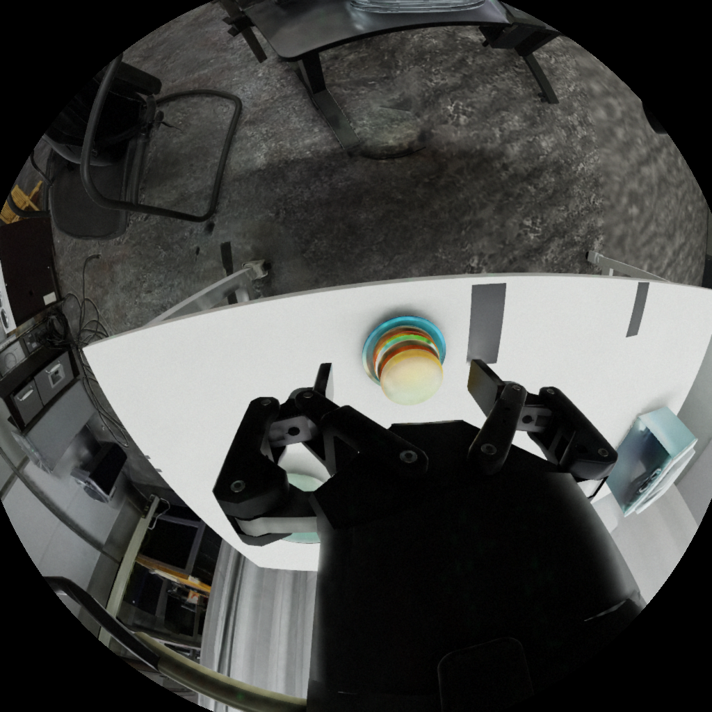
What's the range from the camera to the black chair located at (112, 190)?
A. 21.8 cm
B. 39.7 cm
B. 39.7 cm
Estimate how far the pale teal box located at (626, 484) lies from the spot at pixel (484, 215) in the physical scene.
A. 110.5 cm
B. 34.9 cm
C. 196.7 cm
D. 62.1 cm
A. 110.5 cm
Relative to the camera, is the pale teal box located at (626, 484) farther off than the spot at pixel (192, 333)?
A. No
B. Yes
B. Yes
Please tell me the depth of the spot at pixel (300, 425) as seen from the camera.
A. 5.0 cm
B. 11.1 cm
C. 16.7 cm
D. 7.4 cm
B. 11.1 cm
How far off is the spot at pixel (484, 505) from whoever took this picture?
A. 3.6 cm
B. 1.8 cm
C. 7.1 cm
A. 3.6 cm
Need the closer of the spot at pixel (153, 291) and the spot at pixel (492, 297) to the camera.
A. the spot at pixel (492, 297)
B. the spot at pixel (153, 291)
A. the spot at pixel (492, 297)
